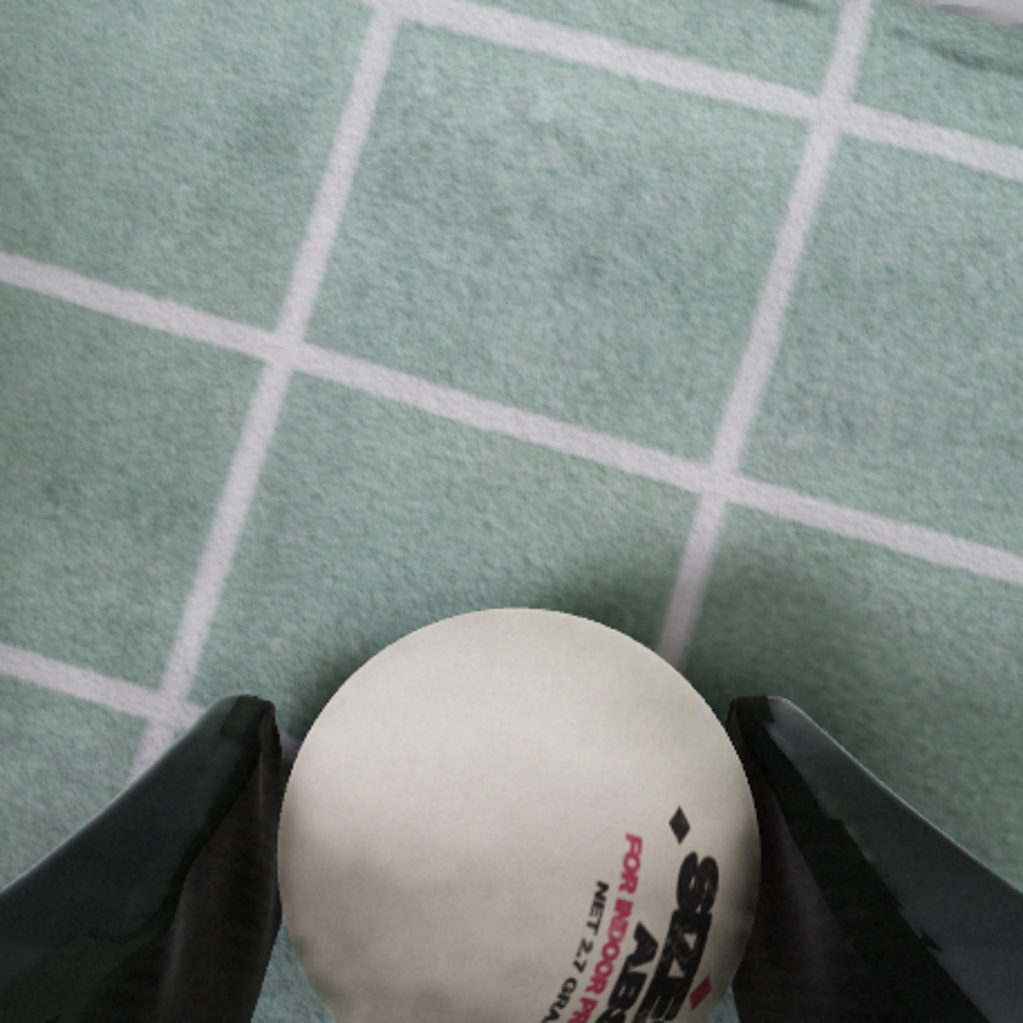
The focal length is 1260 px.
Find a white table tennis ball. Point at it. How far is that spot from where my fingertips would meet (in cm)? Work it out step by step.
Where the fingertips would meet: pixel (513, 777), depth: about 11.8 cm
White table tennis ball: pixel (596, 777), depth: about 9.0 cm
Ahead = object depth - fingertip depth = 9.0 - 11.8 = -2.8 cm
Right of the fingertips: about 0.5 cm
Down from the fingertips: about -0.7 cm
Straight-line distance = sqrt(ahead^2 + right^2 + down^2) = sqrt((-2.8)^2 + 0.5^2 + (-0.7)^2) = 2.9 cm
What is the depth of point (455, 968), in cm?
8.8
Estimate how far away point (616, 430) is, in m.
0.13
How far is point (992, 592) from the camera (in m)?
0.13
